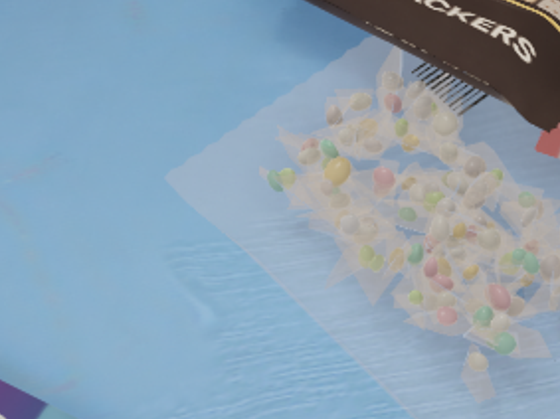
Length of the straight line joining the spot at pixel (481, 70) and the spot at pixel (365, 12)?
1) 0.028 metres
2) 0.014 metres
3) 0.039 metres
4) 0.019 metres
3)
Camera-to-spot at pixel (394, 16) range?
1) 0.824 metres
2) 0.481 metres
1)
Guess how far the spot at pixel (509, 44) is from the lens.
1) 1.682 metres
2) 0.812 metres
2)
How far away does the spot at pixel (549, 109) sit from the point where this was shot?
1) 0.459 metres
2) 0.806 metres
2)
what's the real distance the spot at pixel (410, 42) to the spot at pixel (549, 109)
1) 0.045 metres
2) 0.077 metres
1)
So is the spot at pixel (365, 12) further from the camera than 0.4 metres, would you say?
1) Yes
2) No
1)
Measure the straight-line distance from the spot at pixel (394, 16) to the spot at pixel (527, 42).
1) 0.038 metres
2) 0.018 metres
3) 0.165 metres
4) 0.080 metres
1)
Compute the depth of the spot at pixel (410, 42) in camera coordinates.
1) 0.823 metres
2) 1.638 metres
1)
